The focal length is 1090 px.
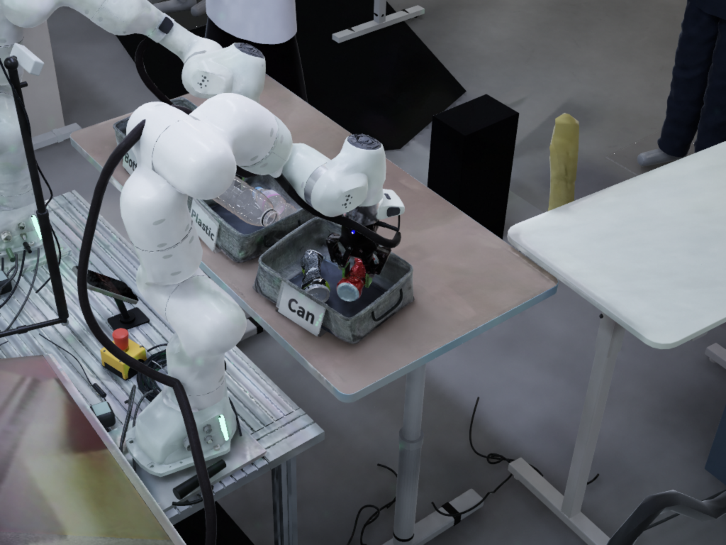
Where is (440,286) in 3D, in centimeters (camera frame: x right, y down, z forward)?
(17.2, 3.1, 240.6)

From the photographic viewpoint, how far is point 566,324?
362.2cm

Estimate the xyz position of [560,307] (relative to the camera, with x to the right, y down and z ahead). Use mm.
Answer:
(670, 119, 3690)

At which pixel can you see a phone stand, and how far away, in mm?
(133, 318), 2495 mm

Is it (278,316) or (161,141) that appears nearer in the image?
(161,141)

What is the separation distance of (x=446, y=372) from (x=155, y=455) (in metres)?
1.477

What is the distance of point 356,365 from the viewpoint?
220.4 cm

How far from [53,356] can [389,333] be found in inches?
28.25

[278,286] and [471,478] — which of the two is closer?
[278,286]

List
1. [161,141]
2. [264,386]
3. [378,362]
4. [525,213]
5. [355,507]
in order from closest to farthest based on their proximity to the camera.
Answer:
[161,141]
[378,362]
[264,386]
[355,507]
[525,213]

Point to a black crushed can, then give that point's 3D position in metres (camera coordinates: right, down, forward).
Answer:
(316, 288), at (-0.099, 0.034, 2.306)

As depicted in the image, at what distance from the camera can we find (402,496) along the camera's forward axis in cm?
271.8

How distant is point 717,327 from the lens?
363.1cm

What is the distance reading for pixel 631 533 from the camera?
1212 mm

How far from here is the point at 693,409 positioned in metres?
3.332

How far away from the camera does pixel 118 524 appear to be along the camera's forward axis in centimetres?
194.1

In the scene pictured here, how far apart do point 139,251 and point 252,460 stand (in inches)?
21.74

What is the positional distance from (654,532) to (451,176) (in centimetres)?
134.4

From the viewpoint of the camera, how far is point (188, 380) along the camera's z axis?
80.92 inches
